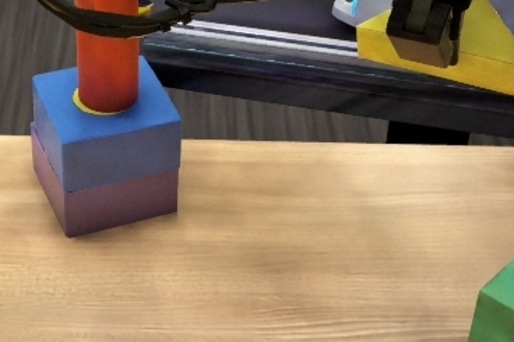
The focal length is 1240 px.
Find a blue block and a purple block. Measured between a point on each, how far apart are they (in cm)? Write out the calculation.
Blue block: at (67, 127), depth: about 73.7 cm
Purple block: at (97, 204), depth: about 76.0 cm
Gap across the image: about 5.1 cm
Depth gap = 76.0 - 73.7 = 2.3 cm
Distance = sqrt(gap across the image^2 + depth gap^2) = sqrt(5.1^2 + 2.3^2) = 5.6 cm
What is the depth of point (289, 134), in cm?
247.4
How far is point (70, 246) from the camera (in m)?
0.76
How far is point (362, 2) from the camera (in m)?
1.12
